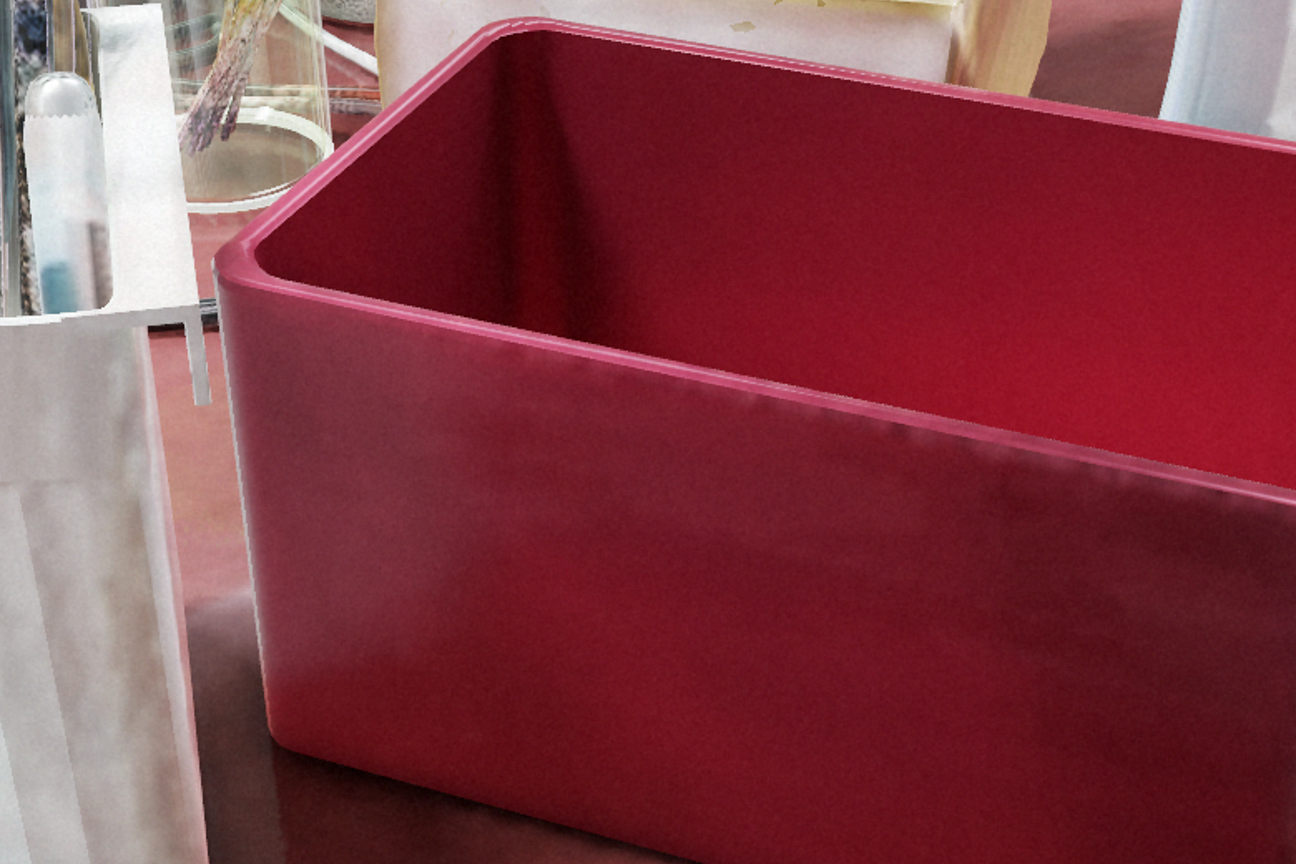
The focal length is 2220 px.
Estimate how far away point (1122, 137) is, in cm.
32.9
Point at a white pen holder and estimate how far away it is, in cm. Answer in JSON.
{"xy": [55, 801], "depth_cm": 27.4}
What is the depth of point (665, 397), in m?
0.268
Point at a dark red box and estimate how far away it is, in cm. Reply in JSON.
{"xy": [780, 530], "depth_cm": 27.3}
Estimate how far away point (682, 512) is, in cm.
27.7
